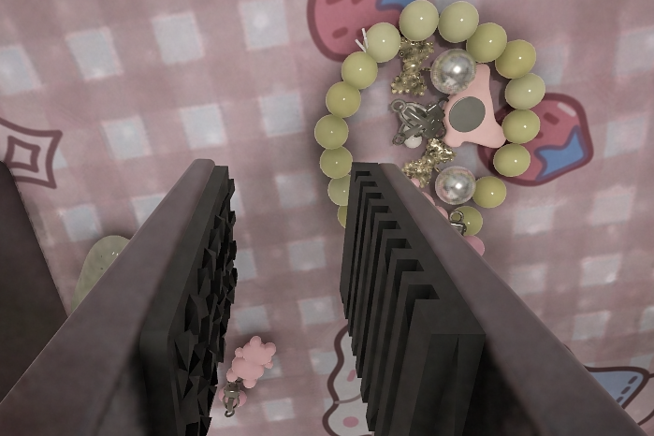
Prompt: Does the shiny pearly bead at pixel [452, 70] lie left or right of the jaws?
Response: From what I can see, right.

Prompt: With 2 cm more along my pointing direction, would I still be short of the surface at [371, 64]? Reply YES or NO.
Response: YES

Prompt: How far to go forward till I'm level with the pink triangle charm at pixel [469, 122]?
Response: 5.4 cm along the approach axis.

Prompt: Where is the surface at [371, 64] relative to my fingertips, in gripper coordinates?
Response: Go 2.2 cm to the right, 2.0 cm up and 5.2 cm forward.

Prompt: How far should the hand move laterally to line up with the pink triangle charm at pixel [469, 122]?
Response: About 5.1 cm to the right, I think.

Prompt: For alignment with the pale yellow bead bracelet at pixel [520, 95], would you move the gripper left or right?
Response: Right, I think.

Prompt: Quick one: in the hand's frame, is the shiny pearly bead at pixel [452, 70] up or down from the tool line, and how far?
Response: Move 1.9 cm up.

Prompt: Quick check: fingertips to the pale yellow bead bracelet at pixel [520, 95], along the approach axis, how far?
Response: Approximately 5.0 cm.

